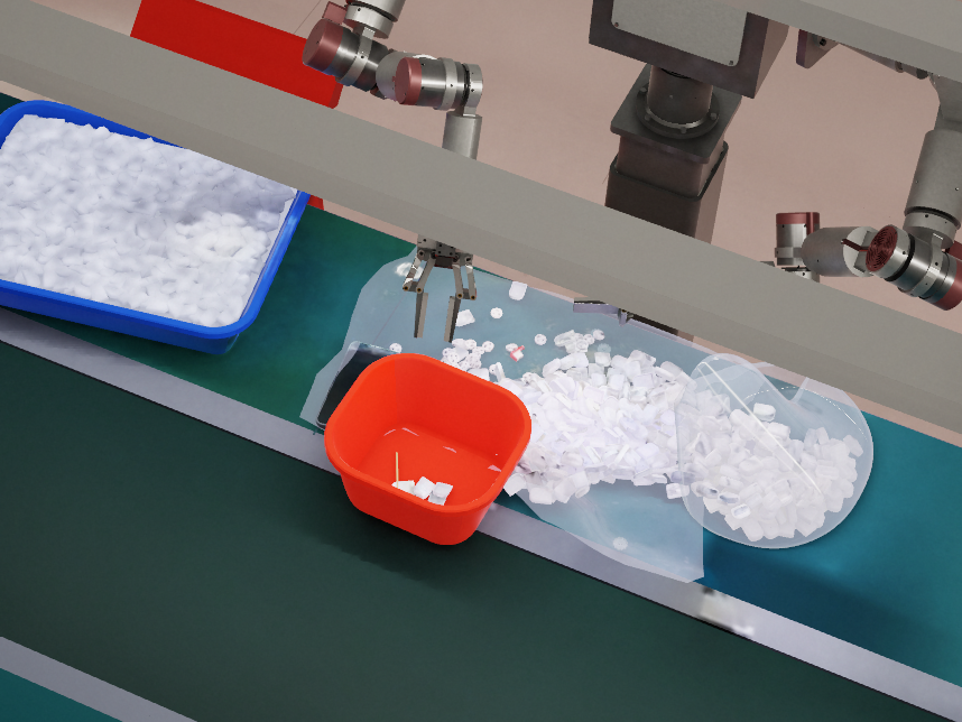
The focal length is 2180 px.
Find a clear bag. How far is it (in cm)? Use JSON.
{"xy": [789, 447], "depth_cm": 300.0}
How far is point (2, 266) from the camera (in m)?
3.167
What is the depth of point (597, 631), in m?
2.921
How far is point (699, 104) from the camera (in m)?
3.426
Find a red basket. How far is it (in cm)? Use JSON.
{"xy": [486, 433], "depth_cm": 308.0}
